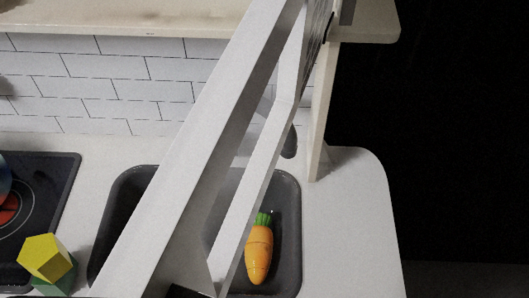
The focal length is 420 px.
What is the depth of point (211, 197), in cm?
12.4
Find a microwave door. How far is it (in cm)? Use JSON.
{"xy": [188, 258], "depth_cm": 12.0}
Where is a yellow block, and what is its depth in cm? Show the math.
Location: (46, 249)
Edge pixels: (26, 237), (61, 276)
Size in the image = sqrt((61 - 26)^2 + (276 - 237)^2) = 52 px
Real size ≈ 5.3 cm
Depth = focal length * real size / size in the image = 420 * 5.3 / 52 = 42.8 cm
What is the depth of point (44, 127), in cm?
59.6
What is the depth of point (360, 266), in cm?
48.6
